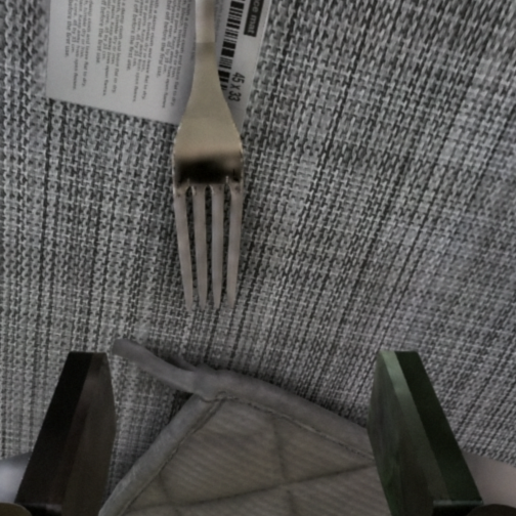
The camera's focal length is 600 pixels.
Q1. L/R offset to the silver fork from the tips? Roughly is fine. Reply in plain English.
A1. Should be 1 centimetre left.

Q2. Is the closest approach of the TCP's axis to the spot at 179,239 within 4 centimetres? Write 1 for yes and 0 for no.
A2. 1

Q3. Along the approach direction, how far must the gripper still advance to reach the silver fork? Roughly is fine. Reply in plain English.
A3. The silver fork: 9 centimetres.

Q4. 4.5 centimetres forward along the gripper axis — would that still leave it short of the spot at 265,347? Write 1 for yes and 0 for no.
A4. 1

Q5. If the hand keeps moving straight where it points, how far until the fingertips are level with the spot at 179,239? Roughly is fine. Reply in plain English.
A5. Around 8 centimetres forward.

